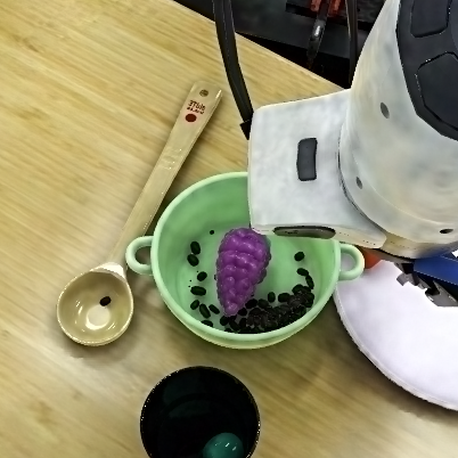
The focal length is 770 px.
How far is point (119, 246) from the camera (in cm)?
66.2
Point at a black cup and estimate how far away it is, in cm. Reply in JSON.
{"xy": [189, 407], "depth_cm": 55.9}
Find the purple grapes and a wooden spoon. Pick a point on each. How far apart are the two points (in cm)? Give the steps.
Purple grapes: pixel (250, 262), depth ≈ 63.9 cm
Wooden spoon: pixel (95, 321), depth ≈ 65.8 cm
Offset in the image plane ≈ 14.0 cm
Depth offset = 65.8 - 63.9 = 1.9 cm
Distance = sqrt(offset in the image plane^2 + depth offset^2) = sqrt(14.0^2 + 1.9^2) = 14.1 cm
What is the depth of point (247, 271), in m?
0.639
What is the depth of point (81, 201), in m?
0.710
